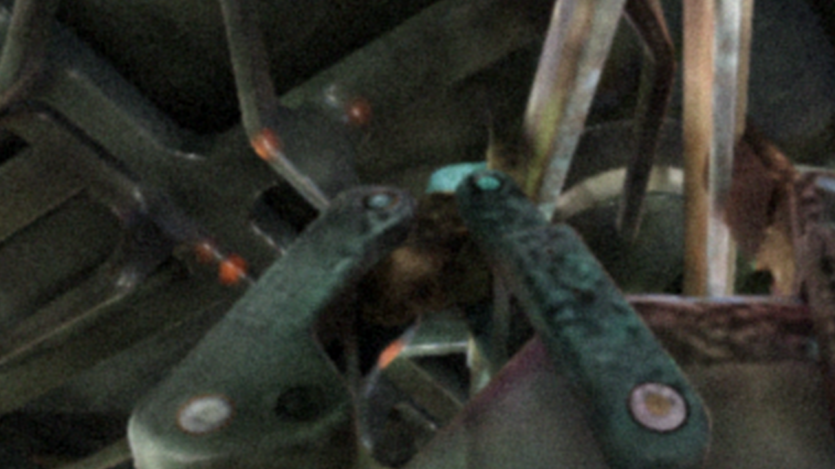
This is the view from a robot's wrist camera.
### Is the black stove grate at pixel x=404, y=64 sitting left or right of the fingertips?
Left

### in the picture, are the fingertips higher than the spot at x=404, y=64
No

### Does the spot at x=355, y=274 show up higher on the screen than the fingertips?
No

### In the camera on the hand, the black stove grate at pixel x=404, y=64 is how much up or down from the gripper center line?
Up: 0.7 cm

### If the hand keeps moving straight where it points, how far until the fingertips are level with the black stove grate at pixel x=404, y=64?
About 3.7 cm

